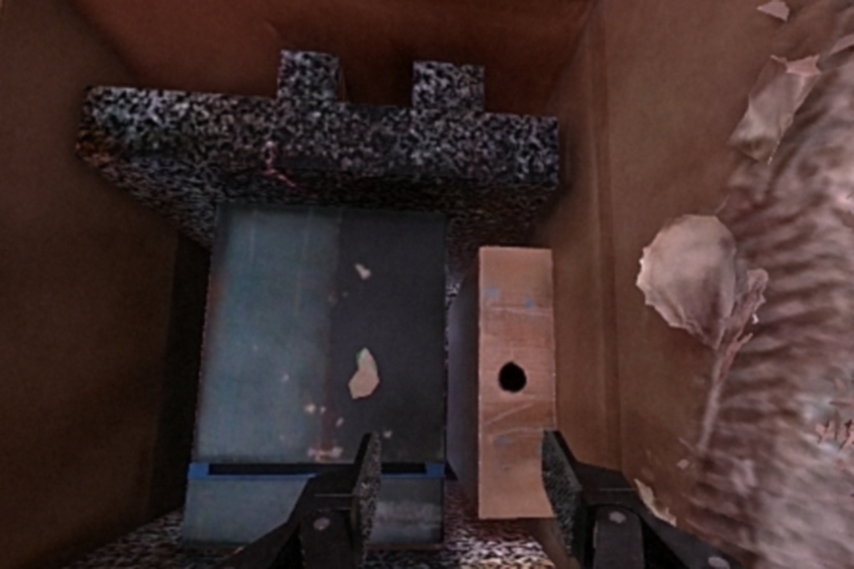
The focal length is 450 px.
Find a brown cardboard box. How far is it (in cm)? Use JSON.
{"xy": [500, 353], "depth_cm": 30.3}
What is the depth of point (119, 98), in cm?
26.4
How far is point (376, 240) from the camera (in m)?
0.331
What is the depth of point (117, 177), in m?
0.281
